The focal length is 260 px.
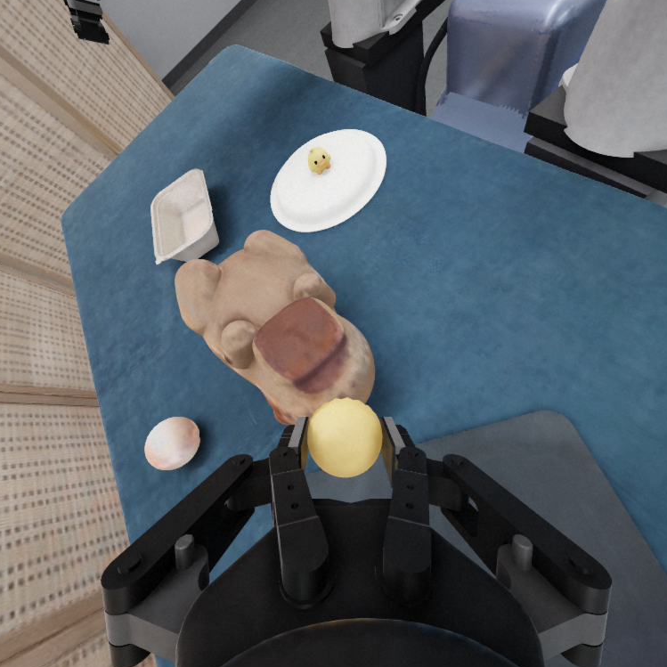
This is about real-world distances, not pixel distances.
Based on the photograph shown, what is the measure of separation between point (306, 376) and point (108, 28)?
59.60 inches

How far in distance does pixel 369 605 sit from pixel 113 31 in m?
1.632

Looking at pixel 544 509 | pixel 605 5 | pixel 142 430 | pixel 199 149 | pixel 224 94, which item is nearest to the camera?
pixel 544 509

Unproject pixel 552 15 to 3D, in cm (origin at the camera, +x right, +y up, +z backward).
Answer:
(29.2, 42.4, -34.2)

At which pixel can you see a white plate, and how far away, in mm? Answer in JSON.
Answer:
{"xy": [304, 191], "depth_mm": 410}

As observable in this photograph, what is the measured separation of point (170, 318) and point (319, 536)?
1.575 feet

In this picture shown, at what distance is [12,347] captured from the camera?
699mm

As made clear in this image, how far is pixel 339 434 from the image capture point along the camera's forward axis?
0.476 feet

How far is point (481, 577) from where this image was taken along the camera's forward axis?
7.0cm

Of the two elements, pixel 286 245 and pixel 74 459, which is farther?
pixel 74 459

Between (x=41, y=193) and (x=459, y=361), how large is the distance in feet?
4.096

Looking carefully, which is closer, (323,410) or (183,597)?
(183,597)

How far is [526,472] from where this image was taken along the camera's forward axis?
22.5cm

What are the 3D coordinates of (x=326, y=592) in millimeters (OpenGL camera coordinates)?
(-2, -64, -66)

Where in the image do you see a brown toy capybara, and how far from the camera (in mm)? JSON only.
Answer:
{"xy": [247, 329], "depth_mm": 215}

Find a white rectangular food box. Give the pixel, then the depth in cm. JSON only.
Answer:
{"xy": [186, 236], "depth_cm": 51.4}

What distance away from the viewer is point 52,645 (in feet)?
1.386

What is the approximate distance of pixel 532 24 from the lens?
359 mm

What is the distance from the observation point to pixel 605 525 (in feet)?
0.655

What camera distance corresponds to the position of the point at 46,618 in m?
0.435
